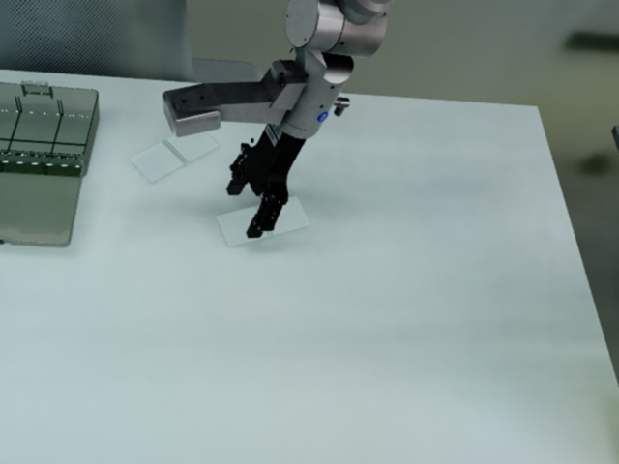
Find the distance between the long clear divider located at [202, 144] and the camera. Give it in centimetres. 98.8
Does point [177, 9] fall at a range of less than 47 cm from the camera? No
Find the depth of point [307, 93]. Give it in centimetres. 74.1
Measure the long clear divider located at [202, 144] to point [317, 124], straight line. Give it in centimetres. 26.2
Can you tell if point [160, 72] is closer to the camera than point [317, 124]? No
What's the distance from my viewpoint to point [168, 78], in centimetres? 108.0
